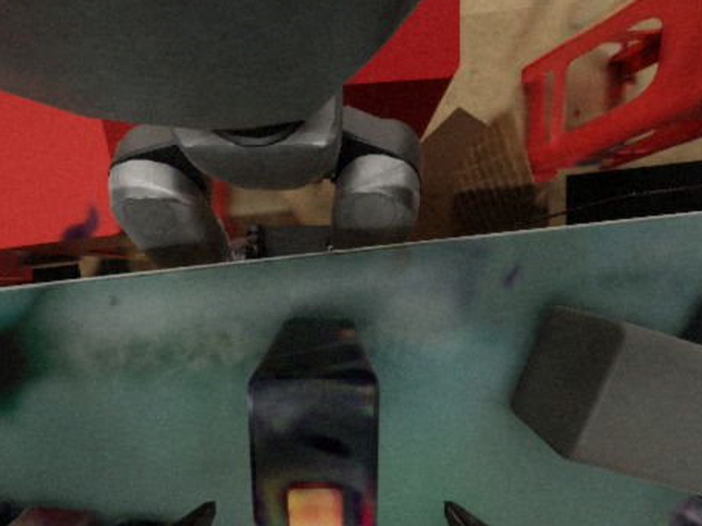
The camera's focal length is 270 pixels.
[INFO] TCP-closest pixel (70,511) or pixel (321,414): Pixel (321,414)
